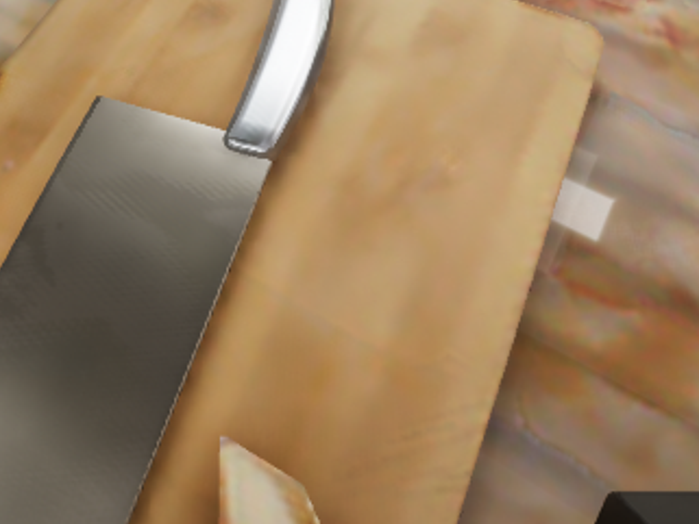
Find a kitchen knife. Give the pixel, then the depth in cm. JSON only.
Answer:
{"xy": [79, 281], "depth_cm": 14.9}

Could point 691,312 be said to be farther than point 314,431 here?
Yes

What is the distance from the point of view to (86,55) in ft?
0.60

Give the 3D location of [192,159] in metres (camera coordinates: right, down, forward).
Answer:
(-0.063, -0.041, 0.170)

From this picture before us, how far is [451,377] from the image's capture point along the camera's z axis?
0.17m

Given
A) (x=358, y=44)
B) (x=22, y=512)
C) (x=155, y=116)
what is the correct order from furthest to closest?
(x=358, y=44), (x=155, y=116), (x=22, y=512)

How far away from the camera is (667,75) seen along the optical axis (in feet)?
0.81

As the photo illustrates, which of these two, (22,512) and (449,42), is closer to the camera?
(22,512)

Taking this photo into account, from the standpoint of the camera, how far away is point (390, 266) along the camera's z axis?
17.6cm

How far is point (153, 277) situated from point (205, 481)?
0.229 feet

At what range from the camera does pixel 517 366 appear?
0.19m

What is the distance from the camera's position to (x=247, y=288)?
16.4cm

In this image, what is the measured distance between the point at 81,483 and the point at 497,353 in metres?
0.14

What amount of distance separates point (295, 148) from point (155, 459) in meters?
0.13

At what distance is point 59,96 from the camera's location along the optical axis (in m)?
0.17

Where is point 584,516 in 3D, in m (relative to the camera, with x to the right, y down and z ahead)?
(0.074, 0.084, 0.177)

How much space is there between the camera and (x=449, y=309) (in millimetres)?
175

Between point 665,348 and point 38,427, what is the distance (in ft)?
0.74
